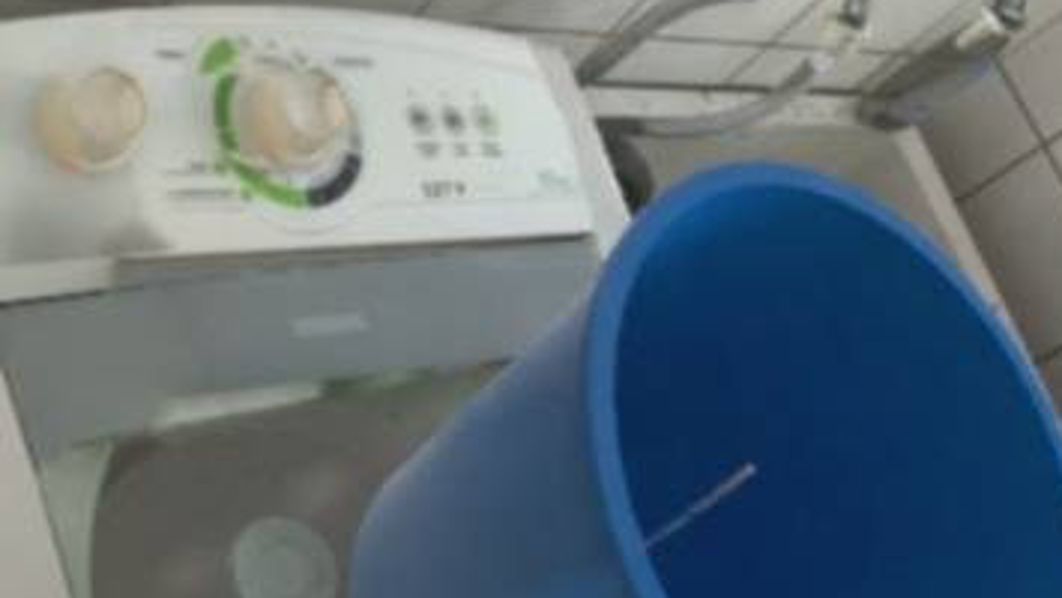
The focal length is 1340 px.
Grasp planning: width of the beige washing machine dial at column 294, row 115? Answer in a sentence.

To fit around the beige washing machine dial at column 294, row 115, the fingers should spread 59 mm.

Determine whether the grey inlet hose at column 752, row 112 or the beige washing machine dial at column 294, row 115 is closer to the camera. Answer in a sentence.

Comparing how far the grey inlet hose at column 752, row 112 and the beige washing machine dial at column 294, row 115 are from the camera, the nearer is the beige washing machine dial.

